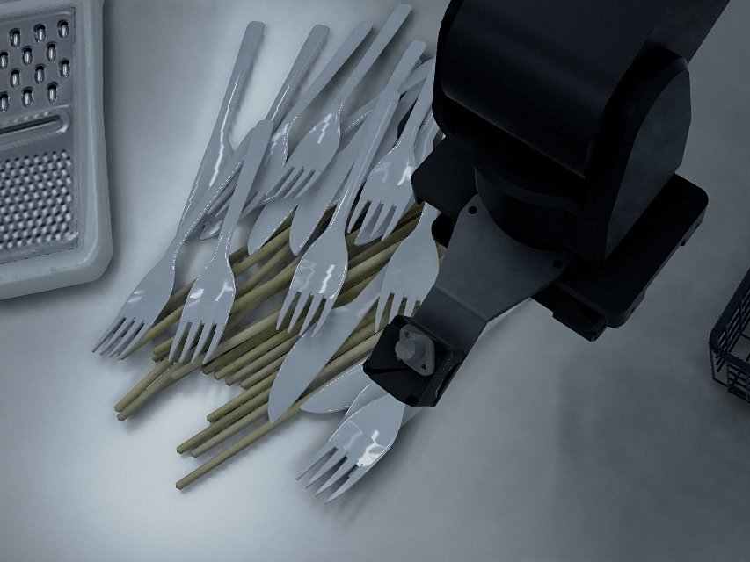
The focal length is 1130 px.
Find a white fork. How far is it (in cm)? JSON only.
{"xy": [367, 433], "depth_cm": 55.7}
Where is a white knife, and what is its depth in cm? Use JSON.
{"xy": [304, 368], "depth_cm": 57.7}
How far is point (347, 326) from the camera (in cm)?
58.5
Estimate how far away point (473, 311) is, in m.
0.418
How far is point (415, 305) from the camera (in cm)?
59.3
